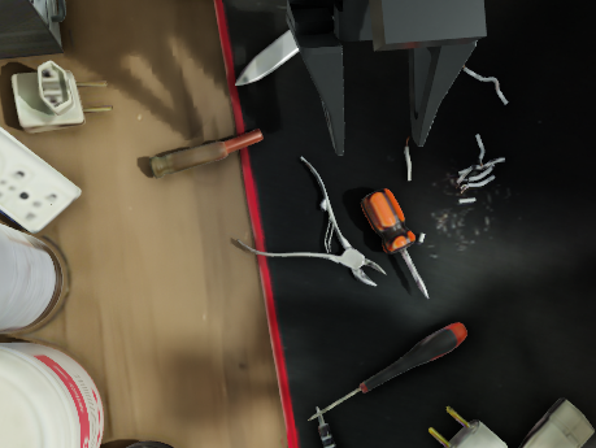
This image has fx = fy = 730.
Q1. How far off is the white plug adapter at pixel (40,108) from whoever took this picture? (Unit: centimeters) Reply in plain English.
A1. It's about 50.0 cm away.

Q2. From the camera, how far is the orange screwdriver at pixel (375,204)? (Unit: centimeters) Reply in plain English.
A2. The orange screwdriver at pixel (375,204) sits about 50.0 cm away.

Q3. Tell me the distance from the viewpoint to the spot at pixel (182,166). (Unit: centimeters) Reply in plain English.
A3. Approximately 50.8 cm.

Q4. Do you think the spot at pixel (39,438) or the spot at pixel (147,218) is closer to the camera? Reply in plain English.
A4. Pretty sure it's the spot at pixel (39,438).

Q5. Say the depth of the spot at pixel (370,277). (Unit: centimeters) Reply in plain English.
A5. 51.6 cm or so.

